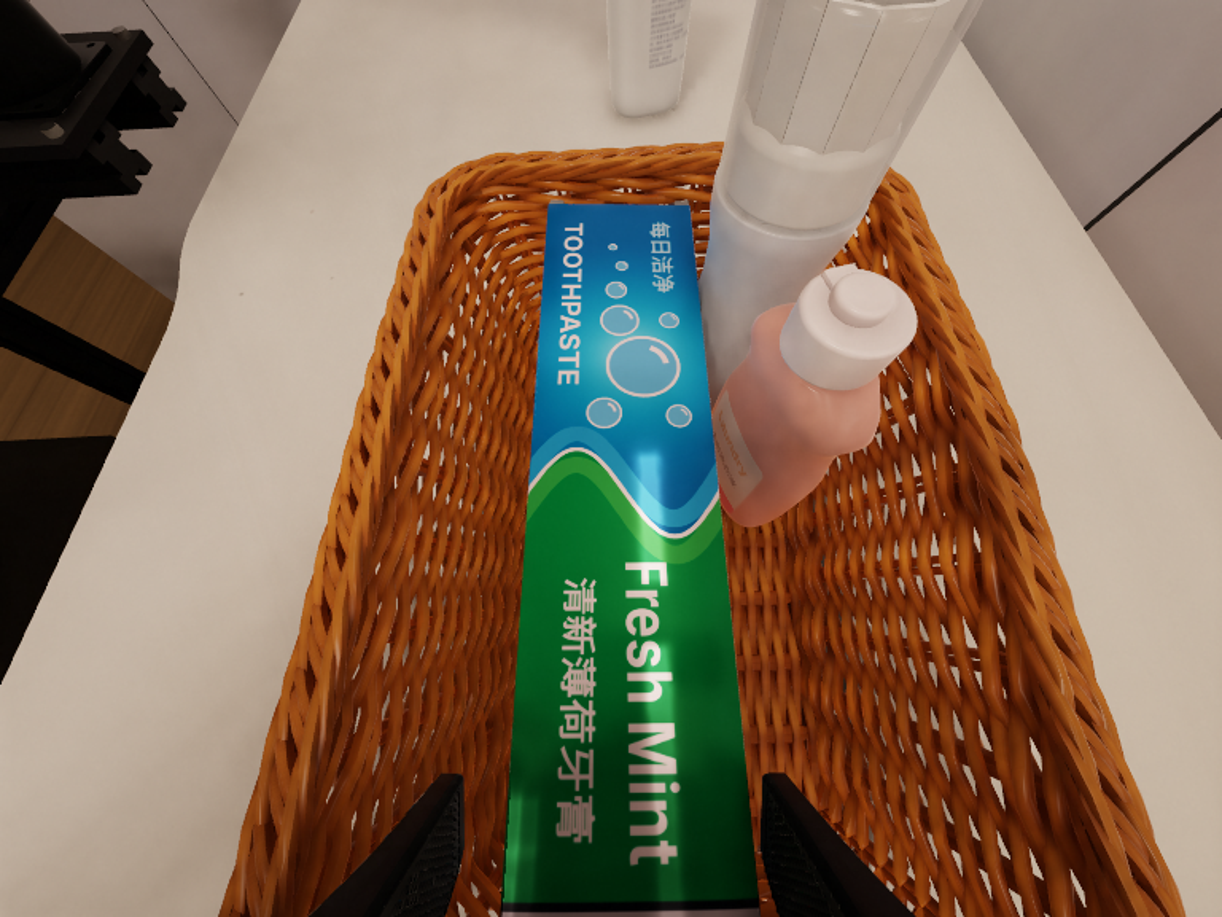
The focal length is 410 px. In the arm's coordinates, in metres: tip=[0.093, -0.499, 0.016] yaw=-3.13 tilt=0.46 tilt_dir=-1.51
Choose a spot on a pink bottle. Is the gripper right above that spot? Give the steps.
Pink bottle: at (762, 444)
Spot straight below the gripper: (613, 767)
Offset right in the image ≈ 0.047 m
Offset up in the image ≈ 0.094 m
Image right, in the arm's axes = (cos(yaw), sin(yaw)) = (cos(-3.13), sin(-3.13)) = (-1.000, -0.012)
Image up, in the arm's axes = (-sin(yaw), cos(yaw)) = (0.012, -1.000)
Move = offset right * image right + offset up * image up = 0.047 * (-1.000, -0.012) + 0.094 * (0.012, -1.000) = (-0.046, -0.095) m
New position = tip + move = (0.093, -0.499) + (-0.046, -0.095) = (0.047, -0.594) m
Distance to move = sqrt((-0.046)^2 + (-0.095)^2) = 0.106 m
Lined up (within 0.02 m)? 0.106 >= 0.02, so no
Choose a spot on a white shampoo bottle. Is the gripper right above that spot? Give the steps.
White shampoo bottle: at (656, 81)
Spot straight below the gripper: (613, 767)
Offset right in the image ≈ 0.032 m
Offset up in the image ≈ 0.410 m
Image right, in the arm's axes = (cos(yaw), sin(yaw)) = (cos(-3.13), sin(-3.13)) = (-1.000, -0.012)
Image up, in the arm's axes = (-sin(yaw), cos(yaw)) = (0.012, -1.000)
Move = offset right * image right + offset up * image up = 0.032 * (-1.000, -0.012) + 0.410 * (0.012, -1.000) = (-0.027, -0.410) m
New position = tip + move = (0.093, -0.499) + (-0.027, -0.410) = (0.066, -0.909) m
Distance to move = sqrt((-0.027)^2 + (-0.410)^2) = 0.411 m
Lined up (within 0.02 m)? 0.411 >= 0.02, so no
